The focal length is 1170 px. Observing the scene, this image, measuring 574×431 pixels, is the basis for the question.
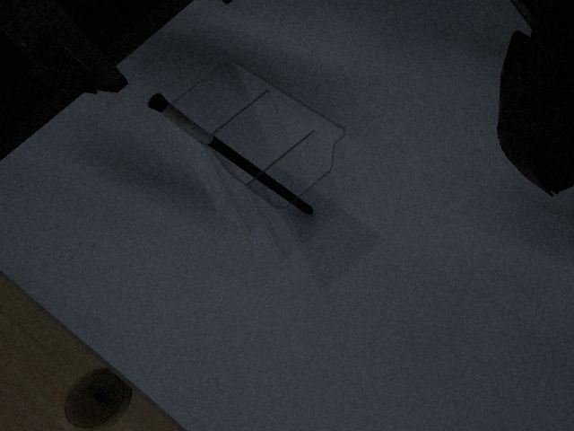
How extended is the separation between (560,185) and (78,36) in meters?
0.314

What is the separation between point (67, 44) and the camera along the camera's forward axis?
738mm

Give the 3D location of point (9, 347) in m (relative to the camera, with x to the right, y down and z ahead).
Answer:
(-0.199, 0.095, 0.837)

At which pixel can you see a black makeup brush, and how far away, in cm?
(155, 101), 70.8 cm

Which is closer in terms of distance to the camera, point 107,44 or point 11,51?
point 11,51

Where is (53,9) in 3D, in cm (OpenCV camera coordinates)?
(-14.9, -13.1, 74.4)

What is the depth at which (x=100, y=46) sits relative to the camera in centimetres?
218.2

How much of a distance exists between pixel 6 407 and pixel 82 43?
10.07 inches

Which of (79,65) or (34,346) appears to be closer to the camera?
(79,65)

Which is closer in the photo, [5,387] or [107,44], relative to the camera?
[5,387]

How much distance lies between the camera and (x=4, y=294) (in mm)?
877

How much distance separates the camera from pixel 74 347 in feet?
2.681

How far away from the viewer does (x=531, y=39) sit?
1.952 feet

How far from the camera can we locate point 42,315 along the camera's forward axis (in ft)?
2.783

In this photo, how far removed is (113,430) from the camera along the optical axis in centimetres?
75.6

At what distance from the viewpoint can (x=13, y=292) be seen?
87.5cm

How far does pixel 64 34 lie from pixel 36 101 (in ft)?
4.690

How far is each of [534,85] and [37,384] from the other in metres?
0.409
